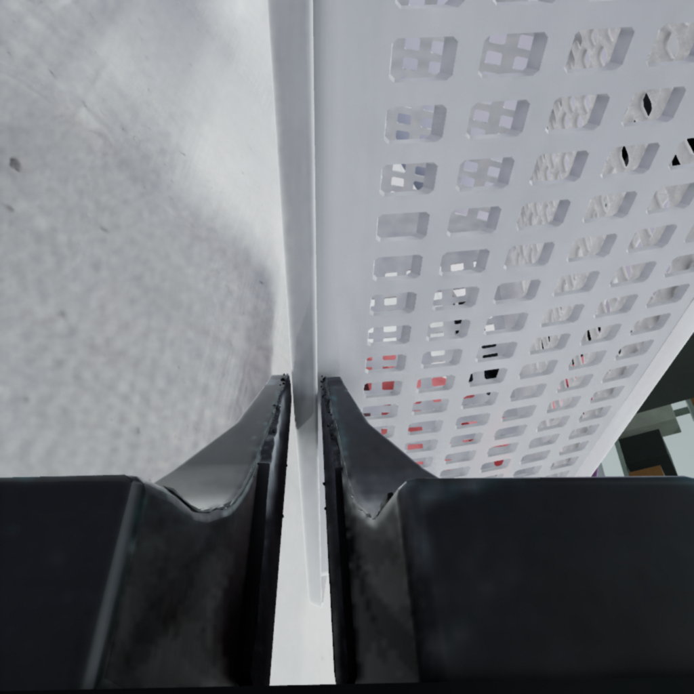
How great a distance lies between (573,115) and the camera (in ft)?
0.921

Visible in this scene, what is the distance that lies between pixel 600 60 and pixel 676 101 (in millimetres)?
172

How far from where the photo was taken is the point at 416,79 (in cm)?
9.5

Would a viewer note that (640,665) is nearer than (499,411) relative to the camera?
Yes

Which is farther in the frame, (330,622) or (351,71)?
(330,622)

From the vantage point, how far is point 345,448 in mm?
99

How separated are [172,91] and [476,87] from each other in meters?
0.363

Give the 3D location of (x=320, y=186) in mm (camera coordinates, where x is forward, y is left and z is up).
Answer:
(108, 4, 28)

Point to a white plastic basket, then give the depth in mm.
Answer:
(331, 245), 118 mm

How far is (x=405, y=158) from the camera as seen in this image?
0.346ft

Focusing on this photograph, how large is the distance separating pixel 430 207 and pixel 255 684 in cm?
8.2

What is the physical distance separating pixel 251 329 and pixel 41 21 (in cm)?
19.8

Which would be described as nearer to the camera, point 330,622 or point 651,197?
point 651,197

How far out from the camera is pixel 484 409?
17.4 cm

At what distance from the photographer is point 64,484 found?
36 mm

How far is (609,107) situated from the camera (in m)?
0.104

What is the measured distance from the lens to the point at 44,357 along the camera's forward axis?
0.833 feet

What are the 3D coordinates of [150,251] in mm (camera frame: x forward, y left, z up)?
(335, 105, 51)
